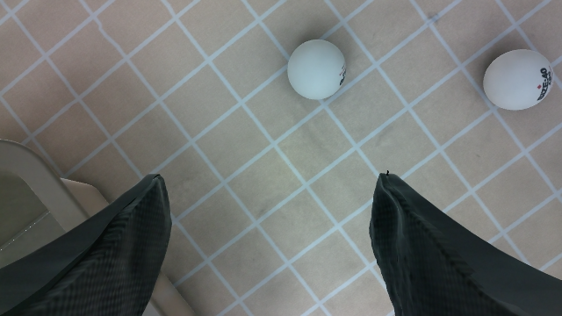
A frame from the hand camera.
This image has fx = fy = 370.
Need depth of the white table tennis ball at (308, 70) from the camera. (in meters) Close to 0.237 m.
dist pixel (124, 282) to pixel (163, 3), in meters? approx 0.242 m
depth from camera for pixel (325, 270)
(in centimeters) Somewhere near 28.4 cm.
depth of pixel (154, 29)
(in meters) It's about 0.277 m away.
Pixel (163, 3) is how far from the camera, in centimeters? That's 27.5 cm.
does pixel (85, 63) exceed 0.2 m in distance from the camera Yes
